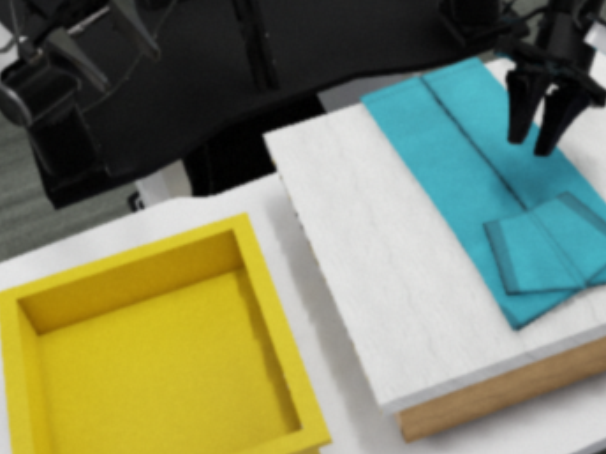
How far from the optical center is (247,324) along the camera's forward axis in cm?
120.4

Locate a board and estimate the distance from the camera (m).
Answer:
(407,270), 1.078 m

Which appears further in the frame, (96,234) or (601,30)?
(96,234)

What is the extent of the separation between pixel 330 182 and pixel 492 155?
7.41 inches

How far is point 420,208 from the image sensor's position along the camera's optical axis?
3.748 ft

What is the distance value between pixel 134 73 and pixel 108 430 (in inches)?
26.06

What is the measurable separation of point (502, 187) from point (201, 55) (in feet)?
2.138

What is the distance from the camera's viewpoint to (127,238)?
1360 millimetres

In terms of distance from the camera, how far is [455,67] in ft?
4.276

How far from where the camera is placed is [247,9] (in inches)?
56.38

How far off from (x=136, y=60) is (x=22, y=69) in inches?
12.12

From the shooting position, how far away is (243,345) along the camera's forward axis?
1182 millimetres

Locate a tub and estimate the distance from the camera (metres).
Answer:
[108, 439], 1.122 metres

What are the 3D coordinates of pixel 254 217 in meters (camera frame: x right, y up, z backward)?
(-0.061, 0.012, -1.344)

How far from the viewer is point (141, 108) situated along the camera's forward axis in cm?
154.4

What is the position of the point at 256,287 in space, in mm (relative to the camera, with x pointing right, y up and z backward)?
(-51, -67, -1151)

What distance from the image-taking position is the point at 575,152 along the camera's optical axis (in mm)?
1161
